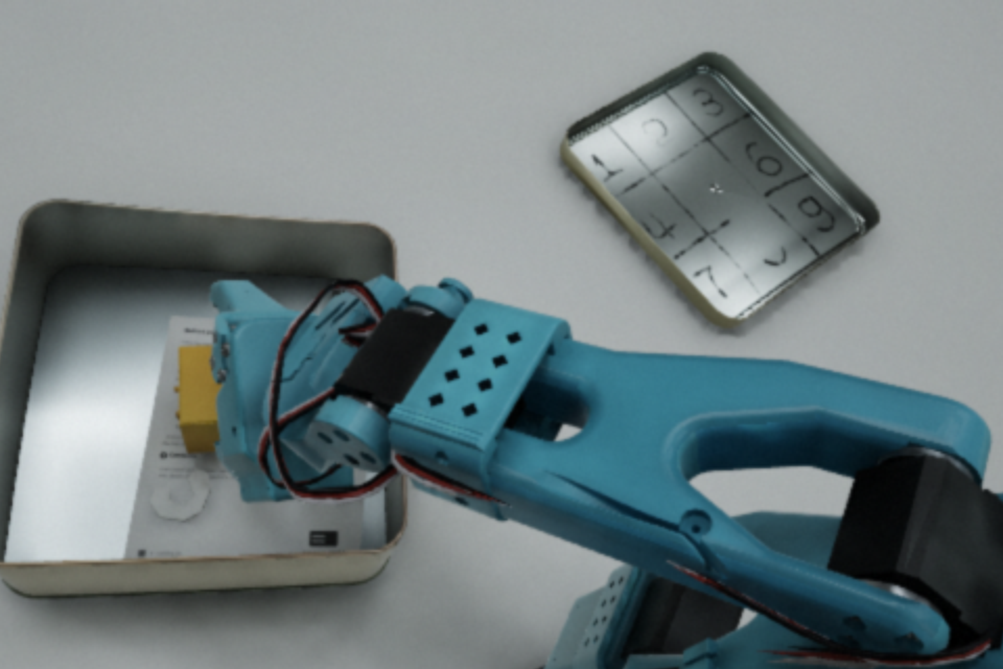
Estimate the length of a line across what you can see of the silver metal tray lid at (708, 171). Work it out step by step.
Physical span ~ 17.6 cm
Endpoints: (633, 90), (804, 276)
Apparent span = sqrt((804 - 633)**2 + (276 - 90)**2) = 253 px
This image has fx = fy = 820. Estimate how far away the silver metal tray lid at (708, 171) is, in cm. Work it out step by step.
Distance from the camera = focal length * physical span / apparent span = 820 * 17.6 / 253 = 57.0 cm
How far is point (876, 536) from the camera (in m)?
0.17
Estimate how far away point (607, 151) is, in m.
0.56
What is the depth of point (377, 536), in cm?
40.9
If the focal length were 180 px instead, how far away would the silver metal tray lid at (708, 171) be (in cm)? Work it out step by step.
Distance from the camera = focal length * physical span / apparent span = 180 * 17.6 / 253 = 12.5 cm
